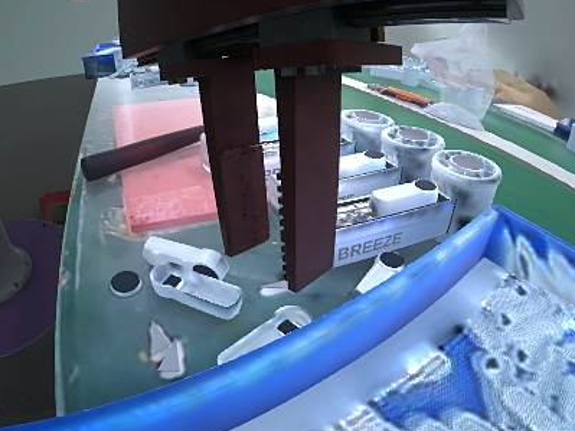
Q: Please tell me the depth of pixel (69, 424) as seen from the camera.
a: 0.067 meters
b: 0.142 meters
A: a
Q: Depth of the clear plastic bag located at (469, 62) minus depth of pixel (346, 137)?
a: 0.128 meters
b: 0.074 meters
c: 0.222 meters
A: c
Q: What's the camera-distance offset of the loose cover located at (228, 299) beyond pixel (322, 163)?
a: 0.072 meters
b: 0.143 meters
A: a
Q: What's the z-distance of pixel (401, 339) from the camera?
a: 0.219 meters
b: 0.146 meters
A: b
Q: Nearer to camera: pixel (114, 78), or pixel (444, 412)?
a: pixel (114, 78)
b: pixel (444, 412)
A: b
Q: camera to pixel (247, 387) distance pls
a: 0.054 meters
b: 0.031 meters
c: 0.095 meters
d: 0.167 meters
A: c
